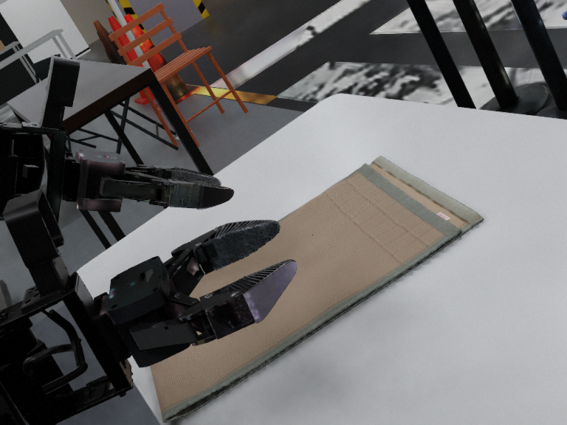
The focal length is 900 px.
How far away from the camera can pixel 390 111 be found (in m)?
1.452

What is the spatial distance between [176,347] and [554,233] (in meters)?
0.409

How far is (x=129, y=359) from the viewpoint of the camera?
3.790ft

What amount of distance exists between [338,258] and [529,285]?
28.7cm

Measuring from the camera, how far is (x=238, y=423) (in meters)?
0.894

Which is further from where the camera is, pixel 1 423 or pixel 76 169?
pixel 76 169

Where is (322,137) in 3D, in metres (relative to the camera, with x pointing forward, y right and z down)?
(1.518, 0.065, -0.126)

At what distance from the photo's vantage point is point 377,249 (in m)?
1.041

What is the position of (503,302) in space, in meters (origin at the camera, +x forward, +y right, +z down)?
(0.839, 0.204, 0.083)

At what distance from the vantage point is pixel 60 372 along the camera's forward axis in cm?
72.4

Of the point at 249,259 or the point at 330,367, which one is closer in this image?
the point at 330,367

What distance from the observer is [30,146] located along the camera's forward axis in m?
0.950

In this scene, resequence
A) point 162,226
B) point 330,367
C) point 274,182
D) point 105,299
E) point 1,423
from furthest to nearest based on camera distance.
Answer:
1. point 162,226
2. point 274,182
3. point 330,367
4. point 105,299
5. point 1,423

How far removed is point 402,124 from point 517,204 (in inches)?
16.49

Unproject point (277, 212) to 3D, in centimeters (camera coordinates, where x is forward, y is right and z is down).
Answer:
(133.0, -0.8, -0.1)

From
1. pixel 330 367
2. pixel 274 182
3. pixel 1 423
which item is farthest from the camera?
pixel 274 182

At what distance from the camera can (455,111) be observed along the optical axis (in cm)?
131.1

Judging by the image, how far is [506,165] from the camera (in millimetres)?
1076

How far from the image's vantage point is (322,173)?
137.0 cm

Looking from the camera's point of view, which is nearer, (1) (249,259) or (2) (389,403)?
(2) (389,403)

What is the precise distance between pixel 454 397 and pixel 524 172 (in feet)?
1.214

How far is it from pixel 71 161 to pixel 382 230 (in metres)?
0.372

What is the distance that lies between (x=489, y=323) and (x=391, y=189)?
372 millimetres
